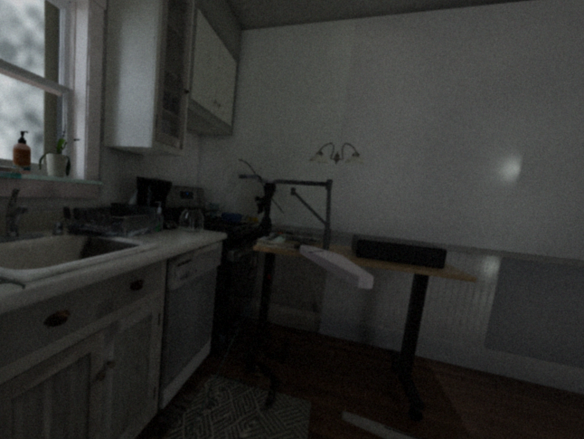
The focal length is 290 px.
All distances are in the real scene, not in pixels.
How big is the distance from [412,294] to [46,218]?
209.6 cm

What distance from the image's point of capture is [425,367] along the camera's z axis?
2.47 metres

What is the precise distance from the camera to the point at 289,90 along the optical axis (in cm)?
264.0

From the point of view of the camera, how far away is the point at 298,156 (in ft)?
8.73

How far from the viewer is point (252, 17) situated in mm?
2478

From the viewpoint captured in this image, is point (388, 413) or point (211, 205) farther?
point (211, 205)

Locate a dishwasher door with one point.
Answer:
[192,279]

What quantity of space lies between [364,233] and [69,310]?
89.08 inches

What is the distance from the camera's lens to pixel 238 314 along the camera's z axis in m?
2.25

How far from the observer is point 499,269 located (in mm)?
2539

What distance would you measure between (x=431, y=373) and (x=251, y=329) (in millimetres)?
1359

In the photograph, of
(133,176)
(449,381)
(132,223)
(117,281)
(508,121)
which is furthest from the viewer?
(508,121)

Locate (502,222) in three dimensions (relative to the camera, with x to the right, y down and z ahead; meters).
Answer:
(1.454, 0.029, 2.517)

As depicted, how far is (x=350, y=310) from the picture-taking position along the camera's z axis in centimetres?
268.1

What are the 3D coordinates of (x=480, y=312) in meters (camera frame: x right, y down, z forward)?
(1.364, 0.707, 2.568)

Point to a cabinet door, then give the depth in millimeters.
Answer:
(175, 105), 1684 millimeters

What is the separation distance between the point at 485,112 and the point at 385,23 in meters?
0.99

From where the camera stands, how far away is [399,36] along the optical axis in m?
2.53

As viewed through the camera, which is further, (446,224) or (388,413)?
(446,224)
